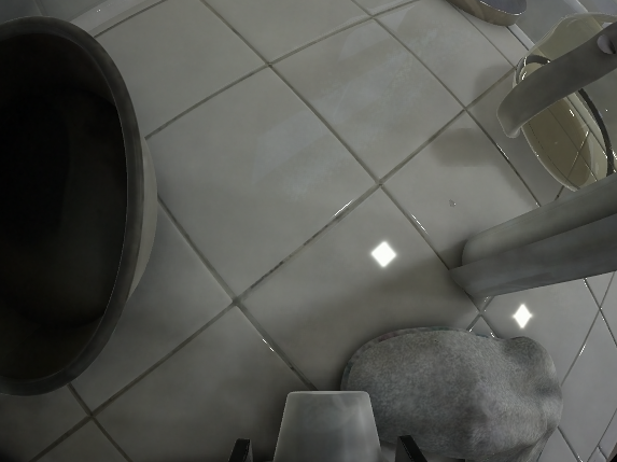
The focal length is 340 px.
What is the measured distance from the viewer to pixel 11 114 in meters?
0.143

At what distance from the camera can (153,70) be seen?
201 millimetres

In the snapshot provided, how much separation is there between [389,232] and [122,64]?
0.707 ft

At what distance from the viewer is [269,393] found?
0.172 metres

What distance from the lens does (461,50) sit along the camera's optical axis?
0.265 meters

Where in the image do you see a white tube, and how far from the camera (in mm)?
[613,228], 95 mm

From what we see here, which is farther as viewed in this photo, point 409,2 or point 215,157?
point 409,2

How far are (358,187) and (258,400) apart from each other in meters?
0.137

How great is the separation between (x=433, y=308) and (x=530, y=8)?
71.5 centimetres

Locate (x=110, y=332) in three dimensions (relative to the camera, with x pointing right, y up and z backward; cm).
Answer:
(-6.9, -3.6, -10.3)

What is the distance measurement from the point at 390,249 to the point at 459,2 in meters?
0.278

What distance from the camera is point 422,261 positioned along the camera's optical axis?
0.207 metres

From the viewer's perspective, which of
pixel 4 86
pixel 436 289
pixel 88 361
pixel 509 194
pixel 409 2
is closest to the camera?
pixel 88 361

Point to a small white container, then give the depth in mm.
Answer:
[327, 441], 128 mm

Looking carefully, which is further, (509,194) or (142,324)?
(509,194)

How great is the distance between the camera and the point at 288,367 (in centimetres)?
17.7

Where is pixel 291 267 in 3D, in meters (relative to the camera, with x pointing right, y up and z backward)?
(-0.010, -0.020, -0.190)

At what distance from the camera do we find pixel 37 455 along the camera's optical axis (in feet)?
0.430

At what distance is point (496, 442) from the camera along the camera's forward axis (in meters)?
0.140
